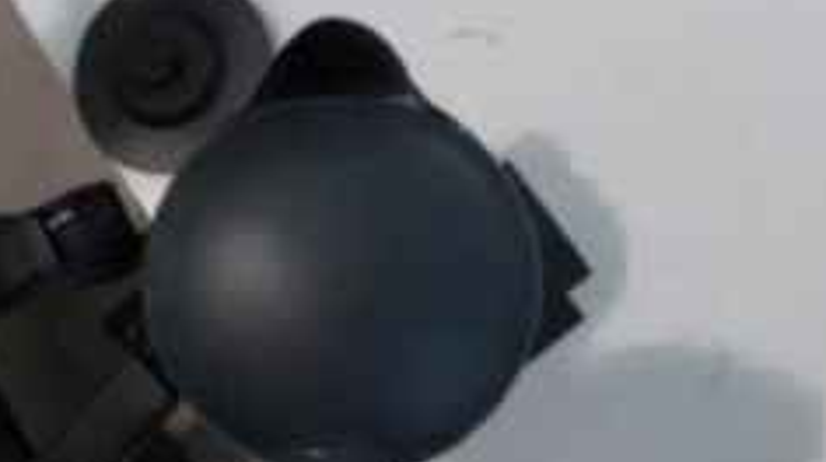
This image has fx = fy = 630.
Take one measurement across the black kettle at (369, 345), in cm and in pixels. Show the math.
Physical size ≈ 10.9 cm
Opposite edges: (150, 225), (493, 414)
Size in pixels = √((493 - 150)² + (414 - 225)²) = 392 px
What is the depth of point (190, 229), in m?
0.164
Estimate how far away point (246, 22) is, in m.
0.409
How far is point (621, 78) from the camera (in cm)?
42.1
